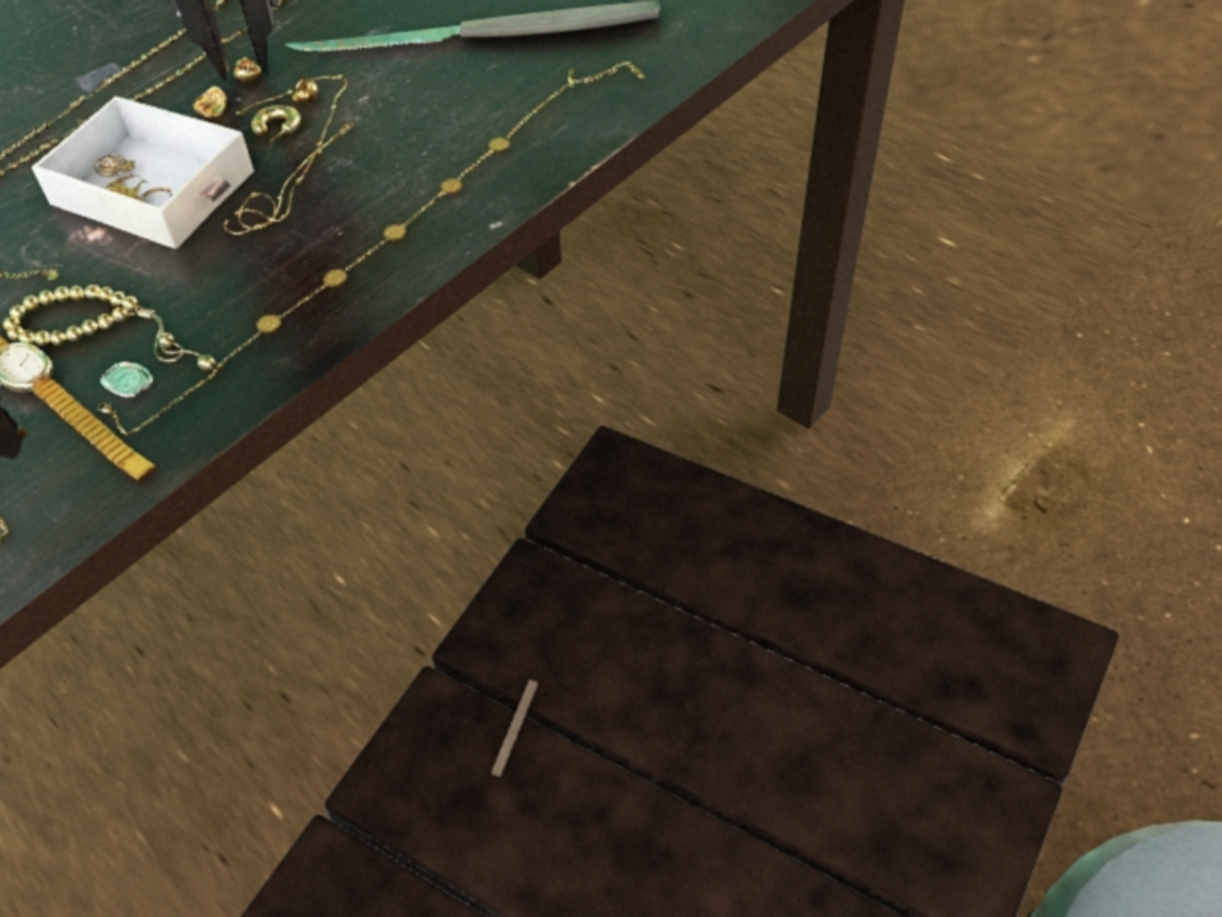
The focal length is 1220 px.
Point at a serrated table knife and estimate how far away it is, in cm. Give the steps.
Position in the image: (533, 21)
Edges: (299, 49), (658, 10)
Span in pixels = sqrt((658 - 299)^2 + (49 - 10)^2) = 361 px
True span: about 20.2 cm
Depth = focal length * true span / span in pixels = 1220 * 20.2 / 361 = 68.3 cm
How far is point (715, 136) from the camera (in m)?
1.71
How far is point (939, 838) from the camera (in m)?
0.62
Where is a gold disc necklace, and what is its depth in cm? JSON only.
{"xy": [454, 187], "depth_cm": 59.9}
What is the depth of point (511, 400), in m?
1.43
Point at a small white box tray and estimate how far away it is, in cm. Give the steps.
Position in the image: (188, 169)
Edges: (65, 139), (226, 197)
Span in pixels = sqrt((226 - 65)^2 + (197 - 139)^2) = 171 px
True span: about 9.0 cm
Depth = focal length * true span / span in pixels = 1220 * 9.0 / 171 = 64.2 cm
